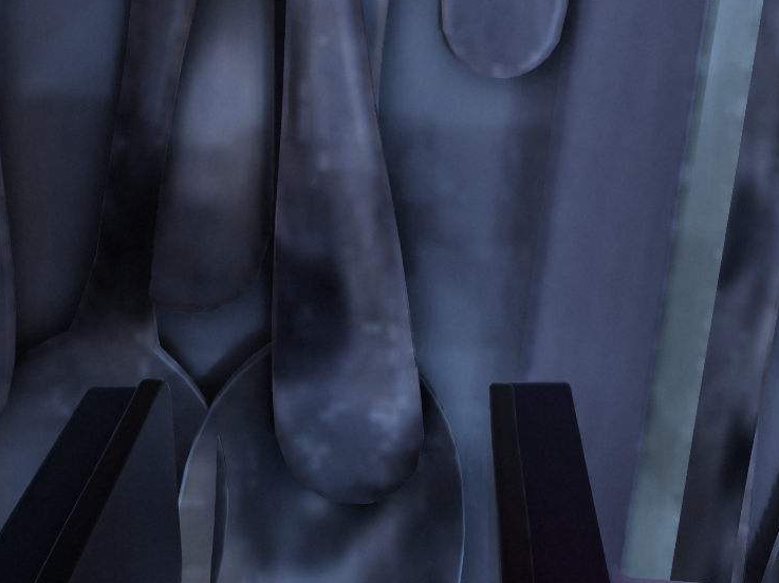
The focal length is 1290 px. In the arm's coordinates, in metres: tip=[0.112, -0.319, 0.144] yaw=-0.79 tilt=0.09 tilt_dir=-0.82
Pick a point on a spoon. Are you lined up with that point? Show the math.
Spoon: pixel (321, 324)
Where the gripper would land: (336, 296)
Gap right in the image ≈ -0.002 m
Gap up in the image ≈ -0.004 m
Image right, in the arm's axes = (cos(yaw), sin(yaw)) = (cos(-0.79), sin(-0.79)) = (0.704, -0.710)
Image up, in the arm's axes = (-sin(yaw), cos(yaw)) = (0.710, 0.704)
Move = gap right · image right + gap up · image up = -0.002 · (0.704, -0.710) + (-0.004) · (0.710, 0.704) = (-0.004, -0.001) m
Target = tip + move = (0.112, -0.319) + (-0.004, -0.001) = (0.108, -0.320) m
Length of the move = √((-0.004)² + (-0.001)²) = 0.004 m
Lined up (within 0.02 m)? 0.004 < 0.02, so yes
